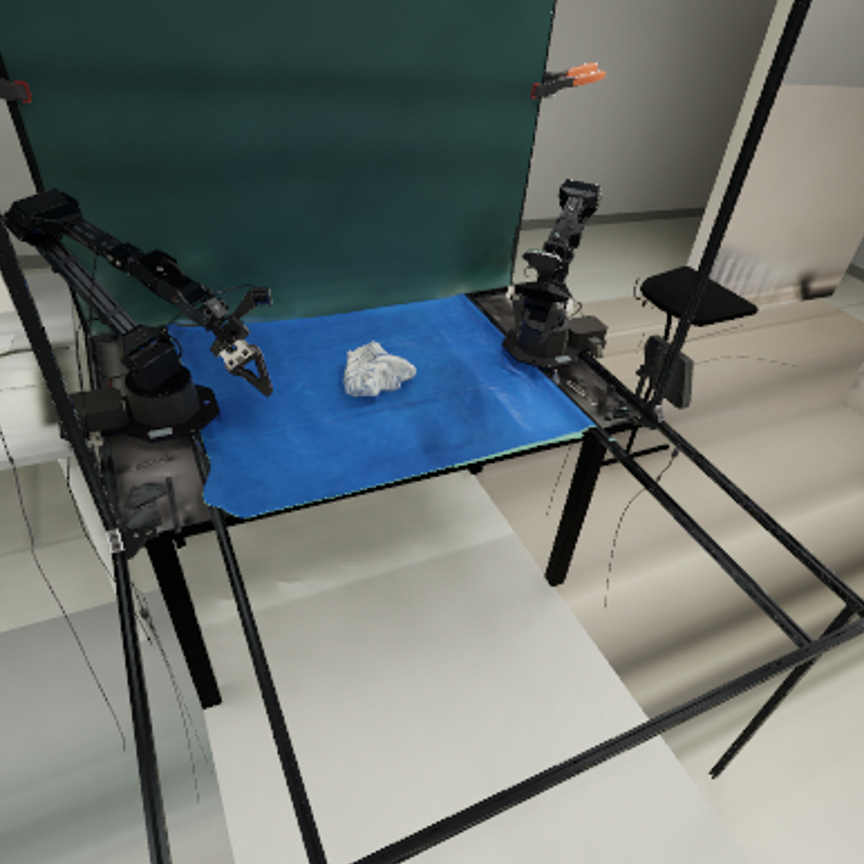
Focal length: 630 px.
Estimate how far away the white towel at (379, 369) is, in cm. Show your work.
Physical size: about 16.7 cm
Edges: (347, 369), (415, 369)
Apparent size = 415 - 347 = 68 px
Distance = focal length * physical size / apparent size = 630 * 16.7 / 68 = 154.7 cm
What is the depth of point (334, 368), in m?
1.596
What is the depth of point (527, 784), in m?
0.858
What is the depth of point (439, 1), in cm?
143.8
